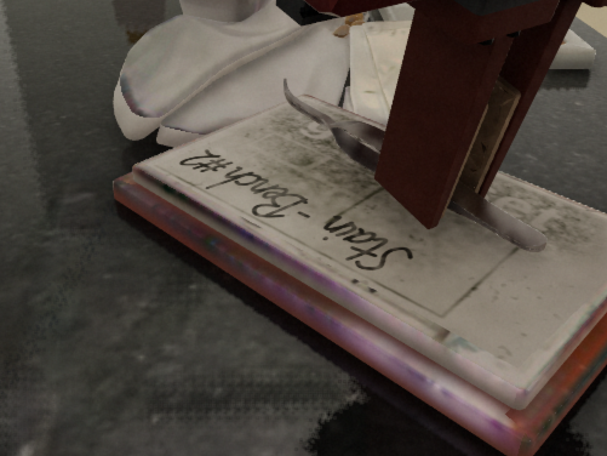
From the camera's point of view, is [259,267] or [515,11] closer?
[515,11]

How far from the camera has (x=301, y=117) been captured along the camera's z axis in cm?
26.0

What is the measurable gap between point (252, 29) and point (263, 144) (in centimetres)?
11.5

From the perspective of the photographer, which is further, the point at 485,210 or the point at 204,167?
the point at 204,167

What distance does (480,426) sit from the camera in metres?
0.154

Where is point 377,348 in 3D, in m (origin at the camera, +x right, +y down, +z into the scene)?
(0.018, 0.029, 0.169)

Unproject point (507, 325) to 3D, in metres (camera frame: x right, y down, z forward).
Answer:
(0.049, 0.023, 0.168)

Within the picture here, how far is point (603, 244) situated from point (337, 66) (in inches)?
6.81

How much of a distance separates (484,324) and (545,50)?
0.218 feet

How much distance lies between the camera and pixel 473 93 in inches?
6.06

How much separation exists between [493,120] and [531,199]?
50mm

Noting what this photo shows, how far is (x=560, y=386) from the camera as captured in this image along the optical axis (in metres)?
0.160

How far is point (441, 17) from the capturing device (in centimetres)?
12.8

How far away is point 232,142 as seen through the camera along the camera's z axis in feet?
0.793

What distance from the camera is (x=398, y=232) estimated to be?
0.199m

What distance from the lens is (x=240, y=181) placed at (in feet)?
0.722

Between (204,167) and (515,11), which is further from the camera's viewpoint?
(204,167)
